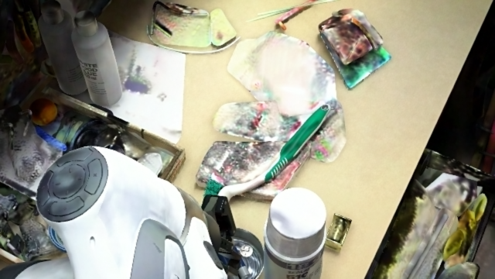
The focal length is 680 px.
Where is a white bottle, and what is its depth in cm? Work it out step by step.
Location: (107, 71)
Edge pixels: (82, 69), (115, 59)
Apparent size = sqrt((115 - 82)^2 + (69 - 59)^2) = 34 px
Physical size ≈ 5.1 cm
Depth = focal length * physical size / apparent size = 680 * 5.1 / 34 = 102.0 cm
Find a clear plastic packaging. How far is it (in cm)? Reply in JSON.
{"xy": [191, 24], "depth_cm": 115.2}
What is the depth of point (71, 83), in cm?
105.0
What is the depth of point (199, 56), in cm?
112.5
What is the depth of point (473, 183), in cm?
115.5
